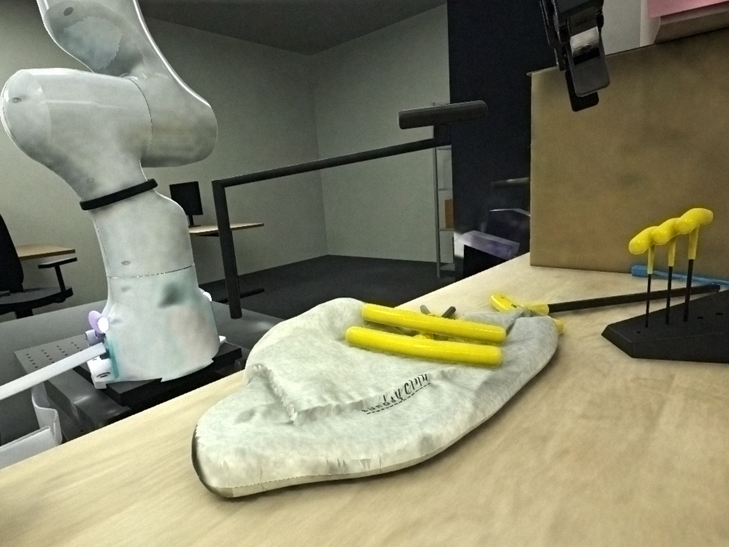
In the depth comparison of the small yellow wrench near (x=684, y=225) and the large yellow-handled wrench near (x=498, y=300), the closer one is the small yellow wrench.
In the depth comparison of point (x=365, y=384) and point (x=148, y=483), the closer one is point (x=148, y=483).
In the depth comparison of the yellow handled wrench near (x=458, y=355) and point (x=368, y=451), the closer one is point (x=368, y=451).
In the depth comparison of point (x=501, y=444) and point (x=718, y=118), the closer one is point (x=501, y=444).
In the depth comparison of point (x=454, y=522) and point (x=360, y=350), the closer one is point (x=454, y=522).
The real-world distance between the large yellow-handled wrench near (x=498, y=300) and point (x=148, y=483) is approximately 412 mm.
